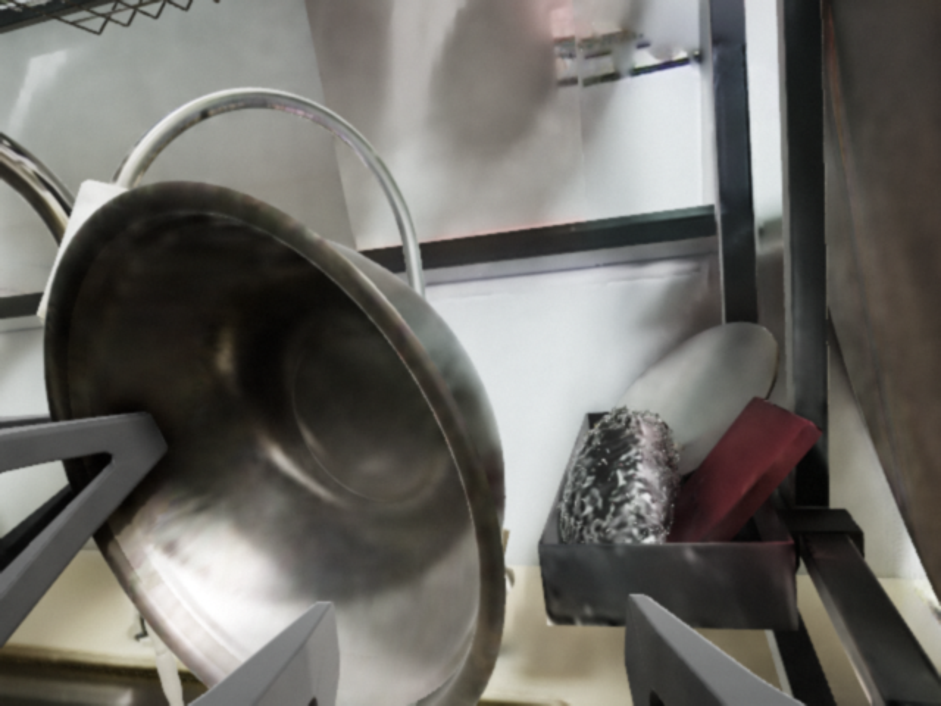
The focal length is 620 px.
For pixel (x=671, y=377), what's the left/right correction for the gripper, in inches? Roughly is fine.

5 right

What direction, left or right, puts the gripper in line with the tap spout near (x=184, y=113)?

left

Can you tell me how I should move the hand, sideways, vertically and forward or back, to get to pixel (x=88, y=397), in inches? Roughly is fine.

5 left, 0 up, 4 forward

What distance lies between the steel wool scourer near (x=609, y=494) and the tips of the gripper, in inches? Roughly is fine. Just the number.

7

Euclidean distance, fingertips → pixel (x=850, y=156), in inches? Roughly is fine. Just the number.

10

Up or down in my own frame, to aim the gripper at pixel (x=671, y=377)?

down

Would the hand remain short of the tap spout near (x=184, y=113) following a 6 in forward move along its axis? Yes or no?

Yes

